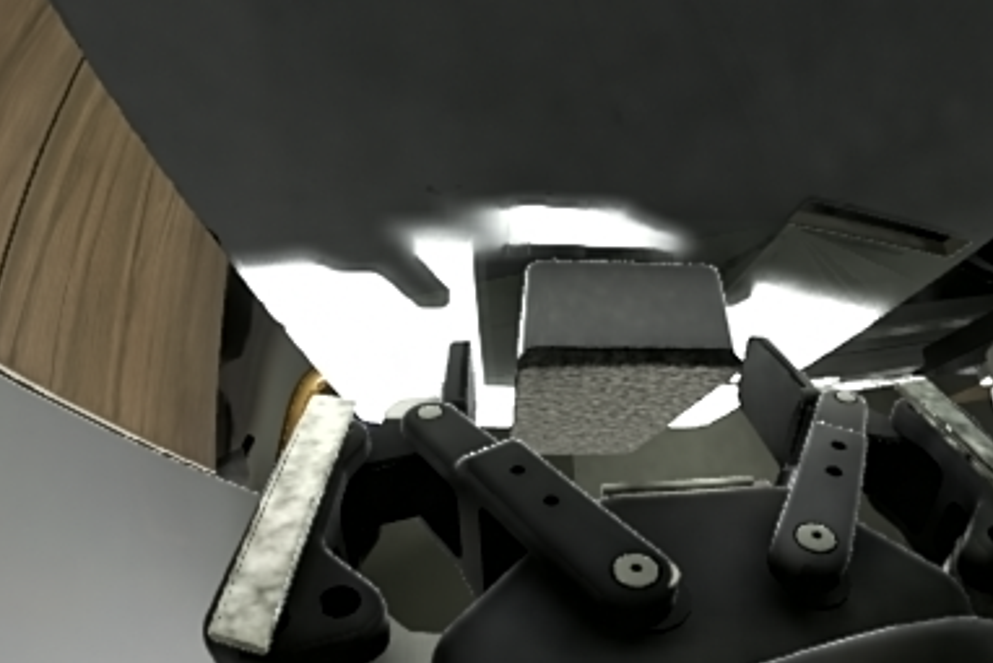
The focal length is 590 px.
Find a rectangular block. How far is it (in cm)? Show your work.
Location: (599, 339)
Edges: (517, 357), (740, 357)
Size in pixels = 740 - 517 = 223 px
Physical size ≈ 5.2 cm
Depth = focal length · physical size / size in pixels = 590 · 5.2 / 223 = 13.8 cm
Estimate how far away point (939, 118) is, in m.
0.08
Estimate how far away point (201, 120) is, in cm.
8.9
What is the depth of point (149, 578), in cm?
56.6
